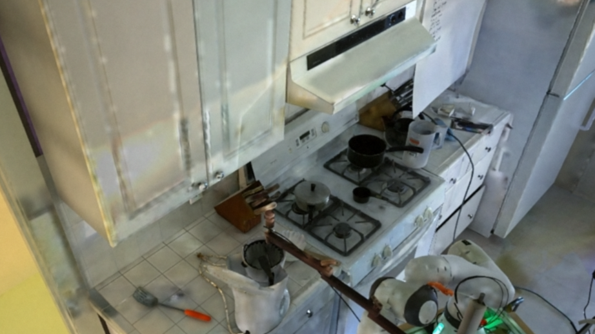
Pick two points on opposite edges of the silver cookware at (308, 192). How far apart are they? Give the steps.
Real span ≈ 15.6 cm
Edges: (294, 192), (329, 192)
Span in the image = 329 - 294 = 35 px
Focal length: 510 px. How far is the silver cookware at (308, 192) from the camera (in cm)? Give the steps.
Depth = focal length × real span / span in the image = 510 × 15.6 / 35 = 227.3 cm
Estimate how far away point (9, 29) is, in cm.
118.7
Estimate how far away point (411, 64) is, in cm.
196.1
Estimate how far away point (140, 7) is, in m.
1.15
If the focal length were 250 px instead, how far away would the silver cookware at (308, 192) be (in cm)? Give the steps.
Depth = focal length × real span / span in the image = 250 × 15.6 / 35 = 111.4 cm
